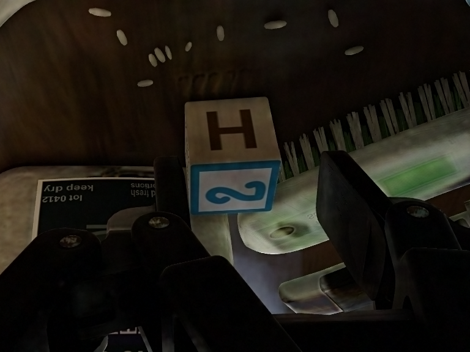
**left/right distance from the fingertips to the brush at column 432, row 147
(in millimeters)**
Right by 66 mm

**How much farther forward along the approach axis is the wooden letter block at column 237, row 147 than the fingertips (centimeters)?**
2.8 cm

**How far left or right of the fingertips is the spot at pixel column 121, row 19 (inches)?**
Left by 1.4 in

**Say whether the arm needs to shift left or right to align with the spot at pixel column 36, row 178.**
Left

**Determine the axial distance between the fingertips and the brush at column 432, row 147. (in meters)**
0.024 m

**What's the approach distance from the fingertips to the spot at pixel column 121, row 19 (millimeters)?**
33 mm

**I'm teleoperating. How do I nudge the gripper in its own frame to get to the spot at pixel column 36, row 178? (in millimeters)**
Left by 71 mm; down by 22 mm; forward by 56 mm

